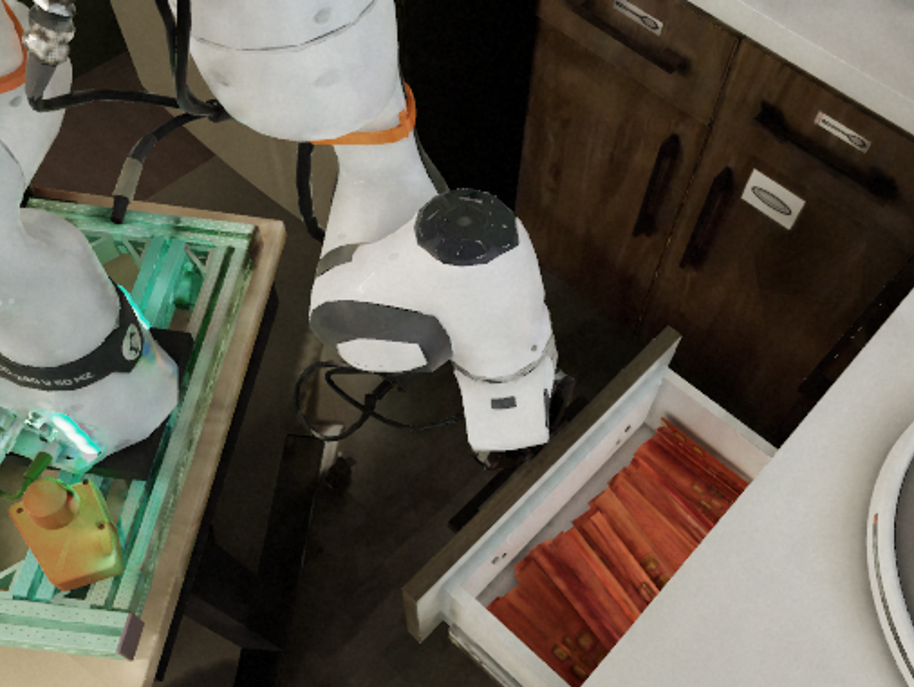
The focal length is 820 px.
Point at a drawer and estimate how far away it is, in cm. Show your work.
Location: (898, 179)
Endpoints: (809, 189), (861, 103)
Size in the image = √((861 - 809)² + (189 - 103)²) = 100 px
Real size ≈ 14.7 cm
Depth = focal length · real size / size in the image = 820 · 14.7 / 100 = 120.5 cm
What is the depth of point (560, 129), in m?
1.498
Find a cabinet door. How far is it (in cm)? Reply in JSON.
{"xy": [629, 150], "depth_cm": 141.6}
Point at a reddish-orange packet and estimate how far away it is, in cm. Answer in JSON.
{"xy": [593, 611], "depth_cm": 83.4}
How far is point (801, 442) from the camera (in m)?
0.792
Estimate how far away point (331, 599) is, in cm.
155.9
